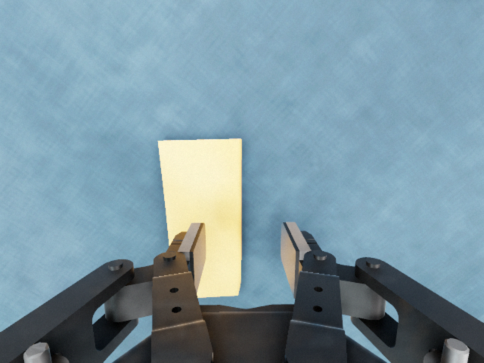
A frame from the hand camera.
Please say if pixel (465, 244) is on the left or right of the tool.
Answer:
right
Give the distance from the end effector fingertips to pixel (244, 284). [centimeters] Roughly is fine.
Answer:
5 cm
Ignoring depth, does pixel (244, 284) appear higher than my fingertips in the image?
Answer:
no
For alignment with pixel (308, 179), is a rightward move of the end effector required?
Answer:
yes
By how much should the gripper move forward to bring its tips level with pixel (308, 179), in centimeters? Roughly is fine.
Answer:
2 cm
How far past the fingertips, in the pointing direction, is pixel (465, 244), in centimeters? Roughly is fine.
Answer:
3 cm
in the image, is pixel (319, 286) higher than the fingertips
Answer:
no
